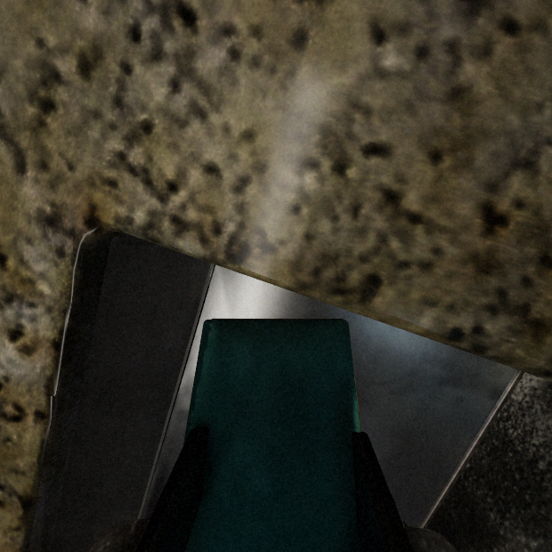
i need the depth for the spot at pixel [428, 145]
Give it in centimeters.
6.6 cm.

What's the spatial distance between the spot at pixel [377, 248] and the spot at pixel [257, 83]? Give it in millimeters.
70 mm.

